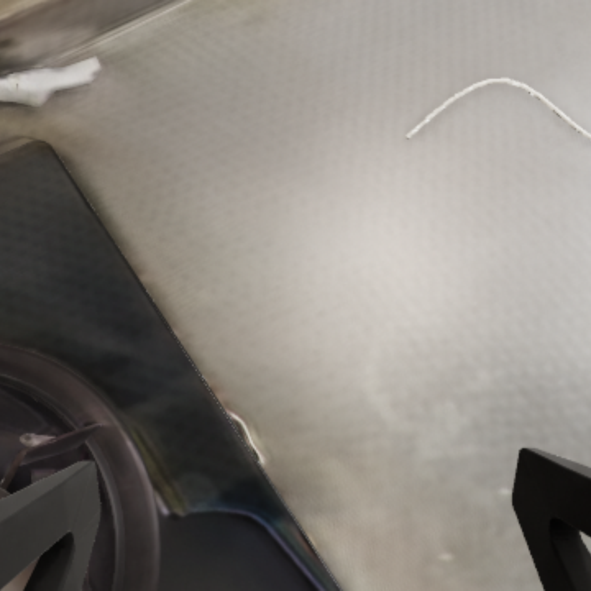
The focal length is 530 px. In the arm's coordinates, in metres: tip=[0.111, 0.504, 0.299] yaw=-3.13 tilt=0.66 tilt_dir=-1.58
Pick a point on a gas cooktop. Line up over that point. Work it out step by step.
Gas cooktop: at (225, 521)
Spot straight below the gripper: (278, 484)
Gap right in the image ≈ -0.029 m
Gap up in the image ≈ -0.021 m
Image right, in the arm's axes = (cos(yaw), sin(yaw)) = (cos(-3.13), sin(-3.13)) = (-1.000, -0.012)
Image up, in the arm's axes = (-sin(yaw), cos(yaw)) = (0.012, -1.000)
Move = gap right × image right + gap up × image up = -0.029 × (-1.000, -0.012) + (-0.021) × (0.012, -1.000) = (0.029, 0.021) m
Target = tip + move = (0.111, 0.504) + (0.029, 0.021) = (0.140, 0.525) m
Length of the move = √(0.029² + 0.021²) = 0.036 m
Lined up to begin with (within 0.02 m)? 0.036 ≥ 0.02, so no
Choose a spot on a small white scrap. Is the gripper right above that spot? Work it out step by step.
Small white scrap: at (56, 77)
Spot straight below the gripper: (278, 484)
Gap right in the image ≈ -0.168 m
Gap up in the image ≈ 0.288 m
Image right, in the arm's axes = (cos(yaw), sin(yaw)) = (cos(-3.13), sin(-3.13)) = (-1.000, -0.012)
Image up, in the arm's axes = (-sin(yaw), cos(yaw)) = (0.012, -1.000)
Move = gap right × image right + gap up × image up = -0.168 × (-1.000, -0.012) + 0.288 × (0.012, -1.000) = (0.171, -0.286) m
Target = tip + move = (0.111, 0.504) + (0.171, -0.286) = (0.282, 0.218) m
Length of the move = √(0.171² + (-0.286)²) = 0.333 m
Lined up (within 0.02 m)? 0.333 ≥ 0.02, so no
